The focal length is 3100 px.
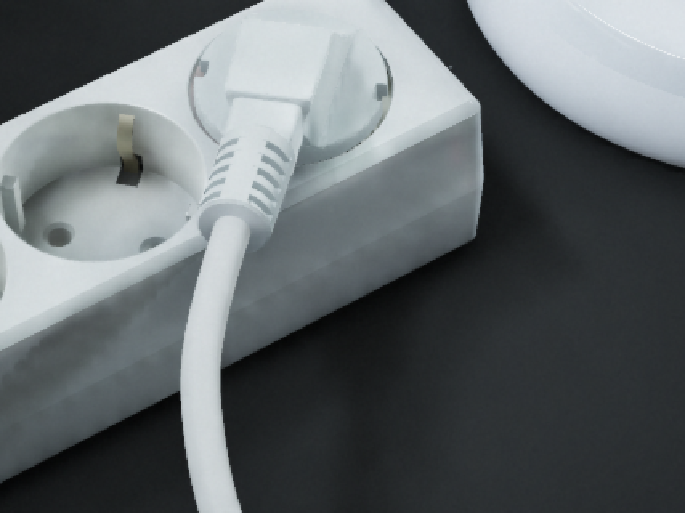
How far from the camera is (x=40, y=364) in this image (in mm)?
561

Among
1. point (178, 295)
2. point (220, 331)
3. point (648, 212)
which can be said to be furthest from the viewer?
point (648, 212)

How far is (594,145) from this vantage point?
634 millimetres

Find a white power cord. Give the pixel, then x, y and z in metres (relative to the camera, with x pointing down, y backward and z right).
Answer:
(207, 331), at (0.013, -0.523, -0.023)

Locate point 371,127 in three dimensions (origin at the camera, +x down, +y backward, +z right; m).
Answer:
(-0.024, -0.583, 0.005)

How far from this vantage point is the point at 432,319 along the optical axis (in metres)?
0.60

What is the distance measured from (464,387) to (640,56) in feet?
0.26

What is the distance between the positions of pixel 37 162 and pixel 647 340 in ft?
0.40

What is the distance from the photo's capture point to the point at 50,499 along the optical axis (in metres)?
0.58

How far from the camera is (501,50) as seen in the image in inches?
25.40

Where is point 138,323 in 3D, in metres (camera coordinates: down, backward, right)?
(0.012, -0.570, -0.037)

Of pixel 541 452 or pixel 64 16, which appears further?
pixel 64 16

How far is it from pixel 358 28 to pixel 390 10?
1.1 centimetres

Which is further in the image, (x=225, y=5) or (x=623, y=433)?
(x=225, y=5)

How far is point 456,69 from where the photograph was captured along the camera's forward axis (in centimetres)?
64.8

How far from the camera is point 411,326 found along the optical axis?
23.79 inches

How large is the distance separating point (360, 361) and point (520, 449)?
0.122ft

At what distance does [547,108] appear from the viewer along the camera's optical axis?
0.64 metres
